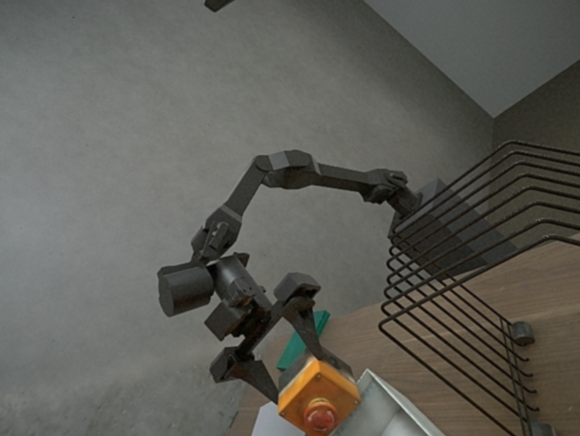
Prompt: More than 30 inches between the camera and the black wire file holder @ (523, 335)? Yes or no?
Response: no

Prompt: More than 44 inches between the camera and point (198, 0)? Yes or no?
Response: yes

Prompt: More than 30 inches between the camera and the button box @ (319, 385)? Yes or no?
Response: no

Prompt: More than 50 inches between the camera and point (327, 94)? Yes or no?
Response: yes

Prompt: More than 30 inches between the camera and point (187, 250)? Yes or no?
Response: yes

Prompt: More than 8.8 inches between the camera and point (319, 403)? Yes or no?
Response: yes

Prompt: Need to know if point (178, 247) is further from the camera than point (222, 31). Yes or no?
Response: no

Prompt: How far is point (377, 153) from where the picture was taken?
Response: 73.0 inches

